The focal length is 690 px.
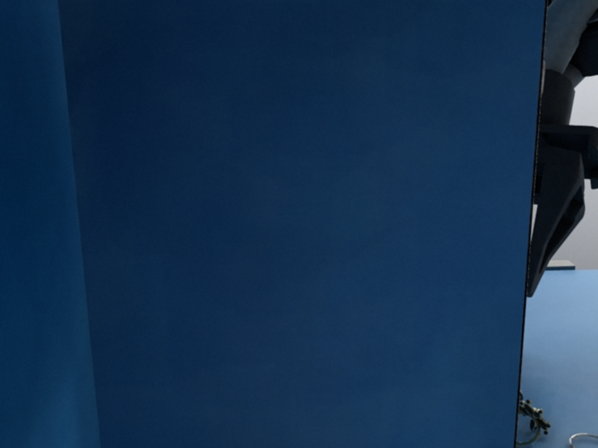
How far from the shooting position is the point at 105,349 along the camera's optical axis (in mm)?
206

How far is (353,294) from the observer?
0.204 metres

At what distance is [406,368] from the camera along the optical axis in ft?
0.690

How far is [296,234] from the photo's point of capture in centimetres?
19.9

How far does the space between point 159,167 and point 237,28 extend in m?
0.044

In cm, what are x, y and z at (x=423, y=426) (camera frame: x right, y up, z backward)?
(3.9, -6.4, -21.6)

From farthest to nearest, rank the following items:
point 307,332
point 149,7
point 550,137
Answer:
point 550,137
point 307,332
point 149,7

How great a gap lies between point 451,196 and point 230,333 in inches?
3.01

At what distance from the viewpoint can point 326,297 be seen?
0.669ft

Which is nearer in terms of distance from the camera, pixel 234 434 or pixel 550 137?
pixel 234 434

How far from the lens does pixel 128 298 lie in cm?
20.2

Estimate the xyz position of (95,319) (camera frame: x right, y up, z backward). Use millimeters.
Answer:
(-60, -28, -203)

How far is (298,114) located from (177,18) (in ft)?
0.135

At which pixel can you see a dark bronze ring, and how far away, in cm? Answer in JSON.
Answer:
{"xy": [534, 422], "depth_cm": 33.3}

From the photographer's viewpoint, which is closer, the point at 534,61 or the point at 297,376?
the point at 534,61

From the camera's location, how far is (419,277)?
203mm

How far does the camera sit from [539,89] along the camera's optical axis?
7.51 inches

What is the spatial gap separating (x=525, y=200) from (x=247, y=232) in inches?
3.17
